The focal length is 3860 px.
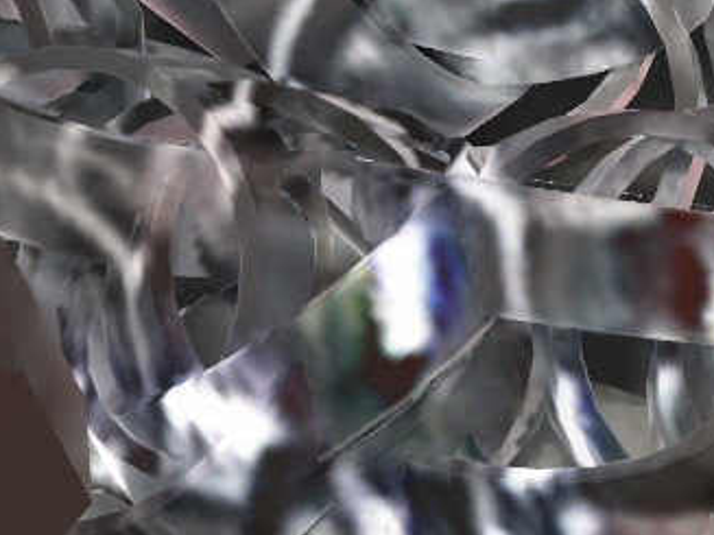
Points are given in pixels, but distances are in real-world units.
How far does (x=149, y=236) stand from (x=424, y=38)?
0.130 ft

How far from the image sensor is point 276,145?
0.383 metres

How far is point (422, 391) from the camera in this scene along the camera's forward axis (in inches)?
14.57

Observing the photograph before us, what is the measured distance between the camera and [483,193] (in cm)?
36.4

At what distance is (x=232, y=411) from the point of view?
14.23 inches

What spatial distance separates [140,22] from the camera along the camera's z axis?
0.402 m

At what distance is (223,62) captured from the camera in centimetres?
41.5

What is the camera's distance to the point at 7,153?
37.7 centimetres

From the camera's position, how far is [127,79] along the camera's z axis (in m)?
0.379

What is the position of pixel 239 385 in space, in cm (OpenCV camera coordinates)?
(-1.1, 1.1, 36.0)

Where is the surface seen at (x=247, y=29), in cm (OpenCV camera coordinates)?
(-1.1, -2.4, 39.0)

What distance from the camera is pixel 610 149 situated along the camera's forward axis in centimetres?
42.0

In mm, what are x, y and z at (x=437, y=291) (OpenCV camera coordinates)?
(8, 2, 362)
